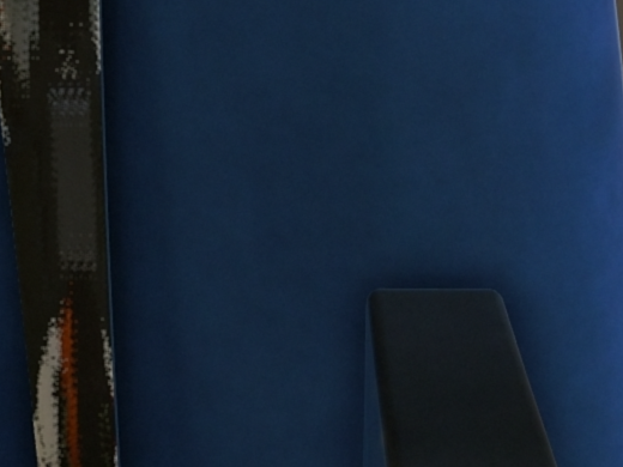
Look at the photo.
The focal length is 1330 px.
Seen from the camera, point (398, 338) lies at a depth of 6.6cm.
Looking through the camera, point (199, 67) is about 8.1cm away.
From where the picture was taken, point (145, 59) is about 8.1cm away.
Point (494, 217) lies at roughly 8.5cm from the camera.
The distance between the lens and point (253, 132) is 8.3cm.
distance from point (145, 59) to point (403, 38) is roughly 1.6cm
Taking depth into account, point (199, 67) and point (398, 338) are 2.4cm apart.
